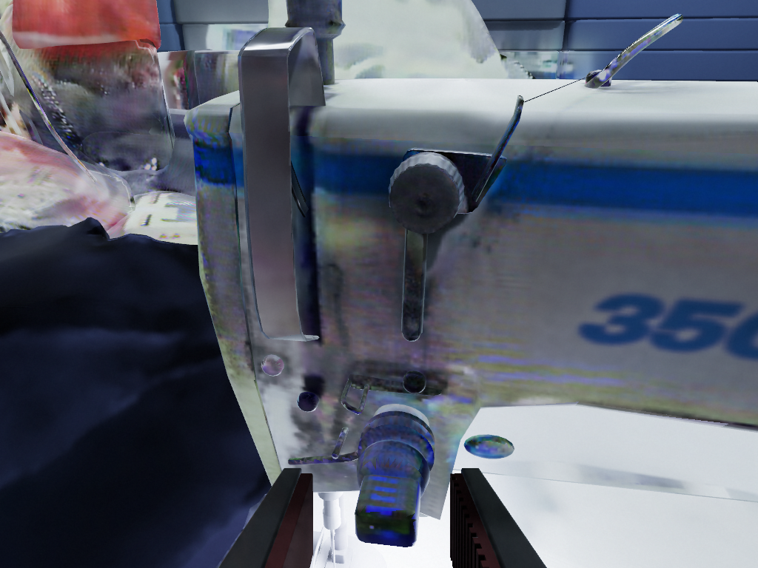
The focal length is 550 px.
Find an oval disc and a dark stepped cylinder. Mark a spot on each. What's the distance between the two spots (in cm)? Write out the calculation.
Oval disc: pixel (481, 446), depth ≈ 18.2 cm
Dark stepped cylinder: pixel (391, 496), depth ≈ 14.8 cm
Offset in the image plane ≈ 3.1 cm
Depth offset = 18.2 − 14.8 = 3.4 cm
Distance = √(offset in the image plane² + depth offset²) = √(3.1² + 3.4²) = 4.6 cm
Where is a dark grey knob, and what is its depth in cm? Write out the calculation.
Position in the image: (430, 208)
Edge pixels: (426, 154), (426, 233)
Span in pixels = 233 − 154 = 79 px
Real span ≈ 1.8 cm
Depth = focal length × real span ÷ span in pixels = 550 × 1.8 ÷ 79 = 12.5 cm
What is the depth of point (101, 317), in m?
0.355
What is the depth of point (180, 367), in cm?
36.2
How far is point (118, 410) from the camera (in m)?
0.323
